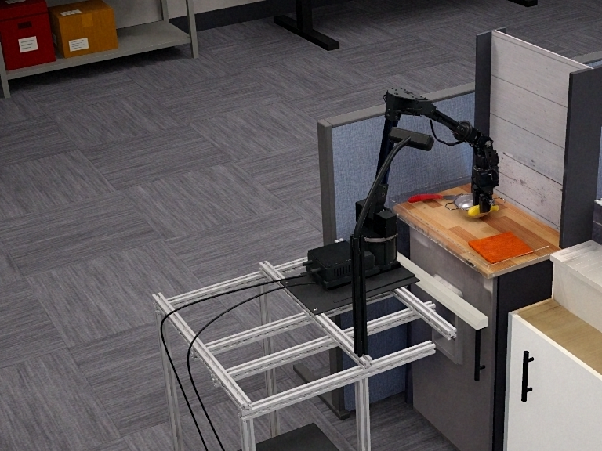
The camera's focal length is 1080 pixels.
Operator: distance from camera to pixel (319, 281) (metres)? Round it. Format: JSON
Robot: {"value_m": 2.3}
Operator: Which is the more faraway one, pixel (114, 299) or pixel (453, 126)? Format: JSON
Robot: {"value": "pixel (114, 299)"}
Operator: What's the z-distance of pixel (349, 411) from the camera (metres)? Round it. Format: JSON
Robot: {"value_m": 2.9}
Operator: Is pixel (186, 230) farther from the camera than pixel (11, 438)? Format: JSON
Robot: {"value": true}
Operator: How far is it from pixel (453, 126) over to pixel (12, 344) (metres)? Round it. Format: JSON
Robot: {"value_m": 1.6}
